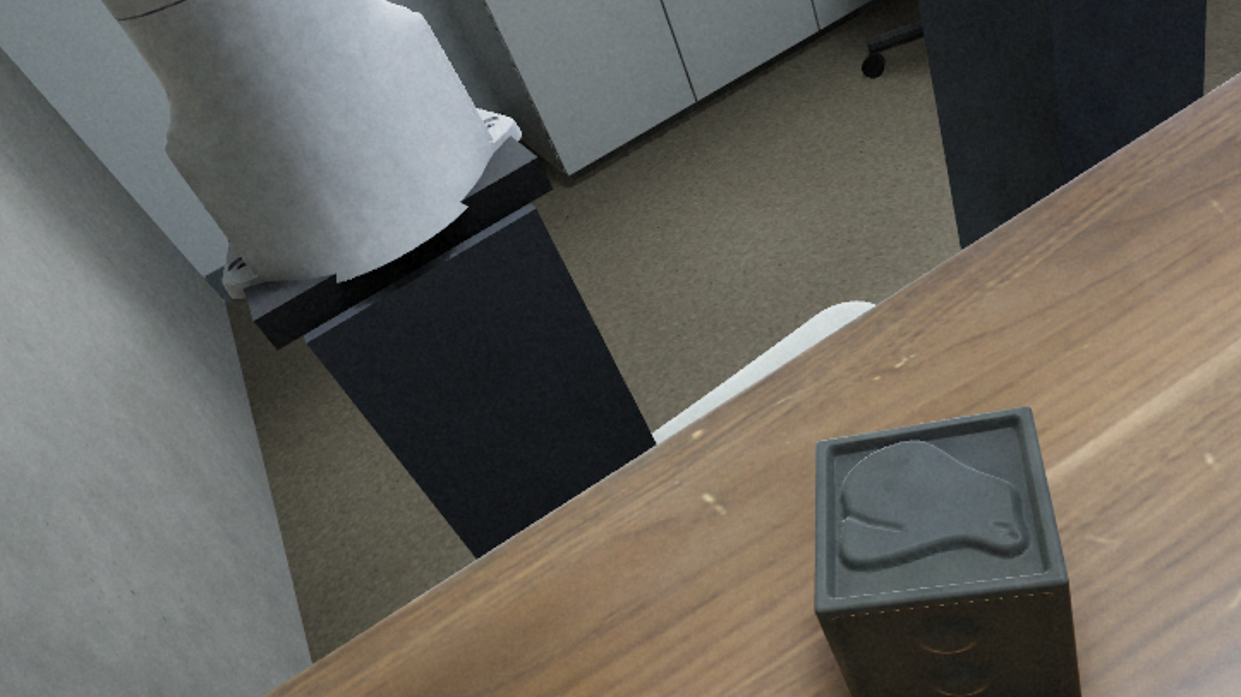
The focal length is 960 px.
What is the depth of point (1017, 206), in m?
0.774
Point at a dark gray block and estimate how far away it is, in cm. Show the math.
Pixel: (941, 618)
Edge pixels: (813, 585), (1064, 557)
Size in pixels = √((1064 - 813)² + (585 - 557)²) = 253 px
True size ≈ 5.3 cm
Distance = focal length · true size / size in pixels = 960 · 5.3 / 253 = 20.1 cm
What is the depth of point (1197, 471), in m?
0.267
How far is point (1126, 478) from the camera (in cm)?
27.3
